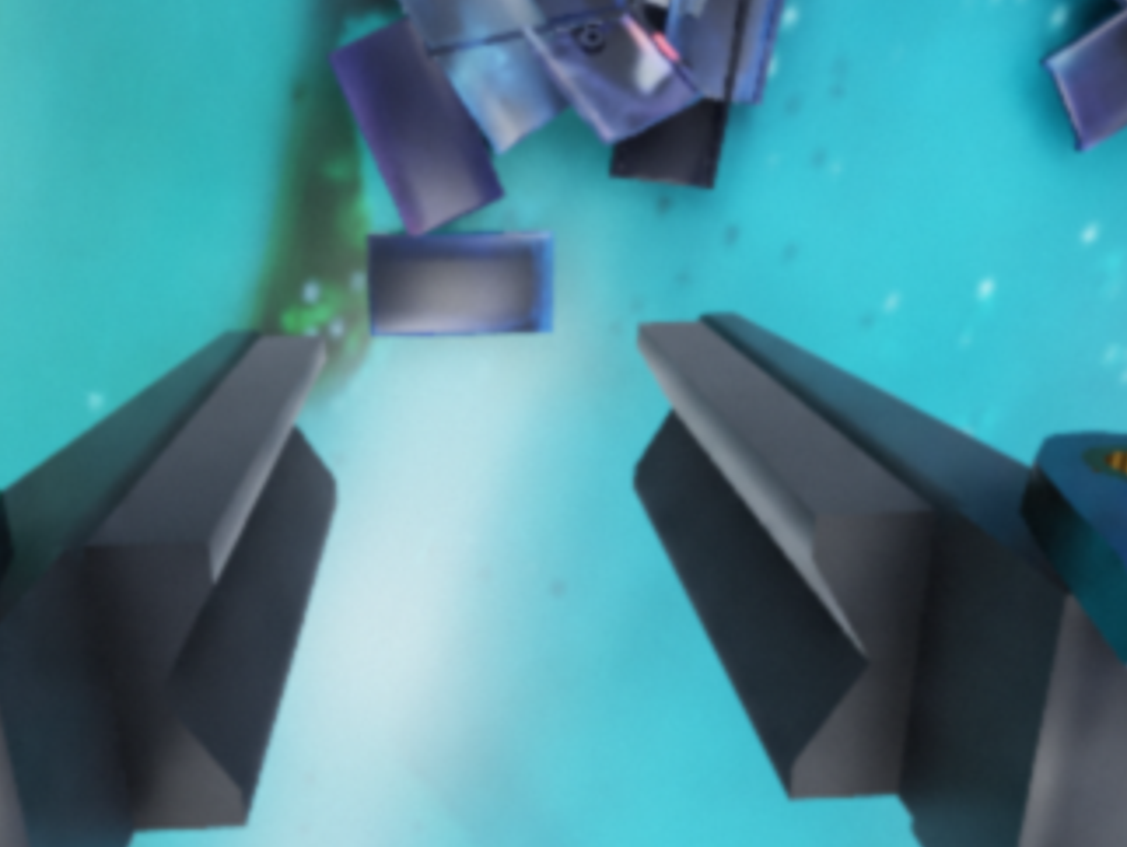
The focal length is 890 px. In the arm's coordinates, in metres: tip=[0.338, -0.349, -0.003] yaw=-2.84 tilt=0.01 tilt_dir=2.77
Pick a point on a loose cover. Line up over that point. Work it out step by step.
Loose cover: pixel (516, 299)
Going straight down, the gripper lands at: (473, 349)
Error right in the image: about 0.007 m
Error up in the image: about 0.008 m
Image right, in the arm's axes = (cos(yaw), sin(yaw)) = (cos(-2.84), sin(-2.84)) = (-0.955, -0.297)
Image up, in the arm's axes = (-sin(yaw), cos(yaw)) = (0.297, -0.955)
Move = error right * image right + error up * image up = 0.007 * (-0.955, -0.297) + 0.008 * (0.297, -0.955) = (-0.004, -0.010) m
Goal = tip + move = (0.338, -0.349) + (-0.004, -0.010) = (0.334, -0.359) m
Distance to move = sqrt((-0.004)^2 + (-0.010)^2) = 0.011 m
Lined up before the move (within 0.02 m)? 0.011 < 0.02, so yes
